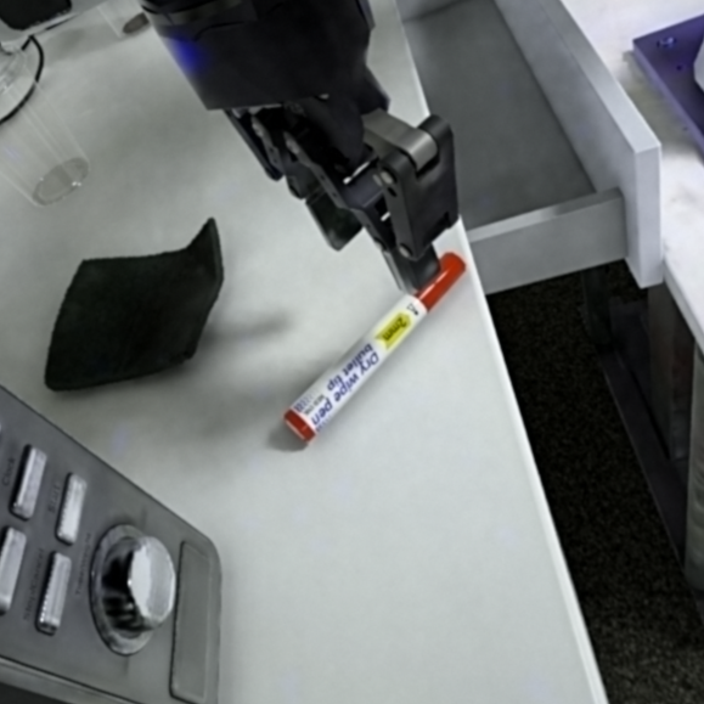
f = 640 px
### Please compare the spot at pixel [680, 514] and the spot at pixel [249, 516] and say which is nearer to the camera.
The spot at pixel [249, 516]

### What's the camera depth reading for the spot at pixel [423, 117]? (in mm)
481 millimetres

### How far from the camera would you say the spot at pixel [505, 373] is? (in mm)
344 millimetres

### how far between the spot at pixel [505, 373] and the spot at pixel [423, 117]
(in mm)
233 millimetres

